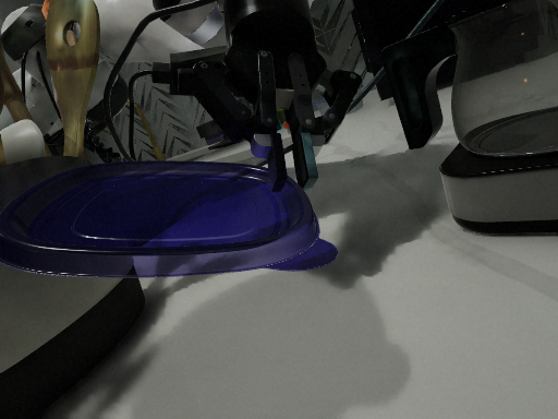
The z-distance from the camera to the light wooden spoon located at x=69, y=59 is 336 millimetres.
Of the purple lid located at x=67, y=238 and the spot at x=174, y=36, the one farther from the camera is the spot at x=174, y=36.
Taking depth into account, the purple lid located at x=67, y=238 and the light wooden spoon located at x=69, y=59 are 221 millimetres apart.
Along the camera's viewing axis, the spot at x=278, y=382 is 207 millimetres out.
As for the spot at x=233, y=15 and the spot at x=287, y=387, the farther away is the spot at x=233, y=15.
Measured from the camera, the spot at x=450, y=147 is 489 millimetres away.
